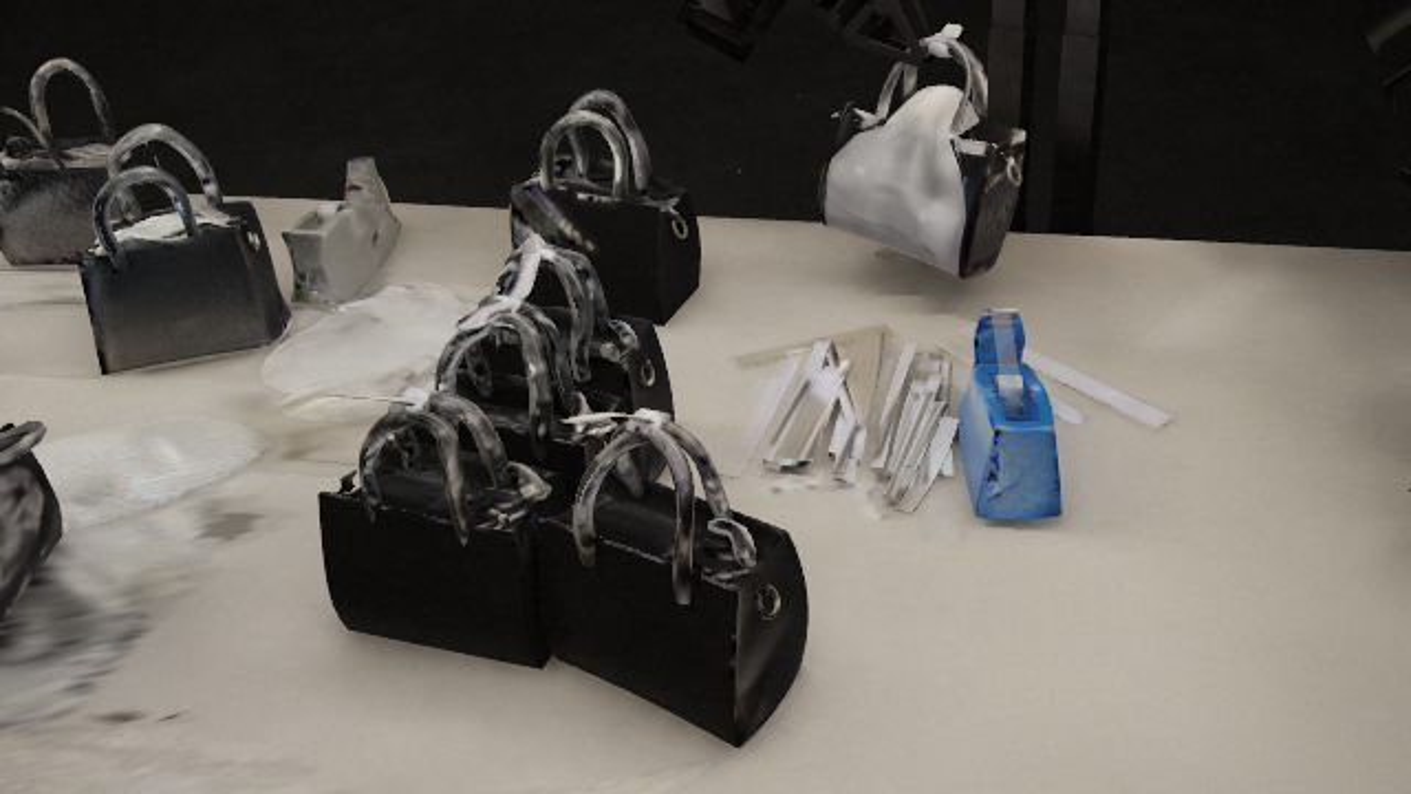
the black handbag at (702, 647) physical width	0.21 meters
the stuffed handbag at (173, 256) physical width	0.20 meters
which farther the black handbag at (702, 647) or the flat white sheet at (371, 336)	The flat white sheet
